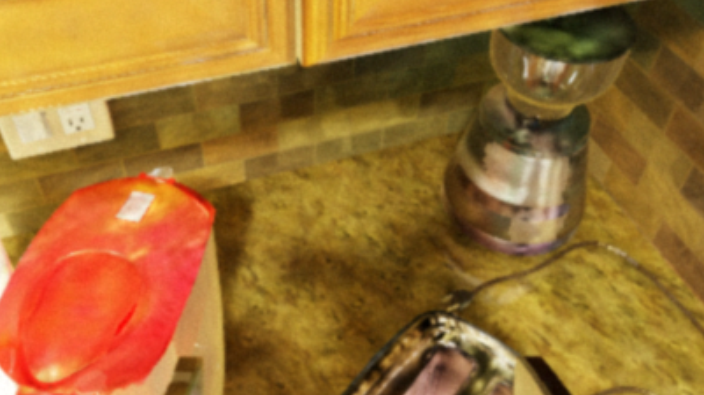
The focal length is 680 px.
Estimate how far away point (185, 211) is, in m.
0.555
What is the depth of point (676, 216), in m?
0.795
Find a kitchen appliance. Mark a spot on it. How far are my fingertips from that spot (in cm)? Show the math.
Where the fingertips would meet: at (356, 365), depth ≈ 19.9 cm
Kitchen appliance: at (529, 211), depth ≈ 79.0 cm
Ahead = object depth − fingertip depth = 79.0 − 19.9 = 59.1 cm
Right of the fingertips ≈ 24.3 cm
Down from the fingertips ≈ 4.3 cm
Distance = √(ahead² + right² + down²) = √(59.1² + 24.3² + 4.3²) = 64.0 cm
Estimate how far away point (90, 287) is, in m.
0.500
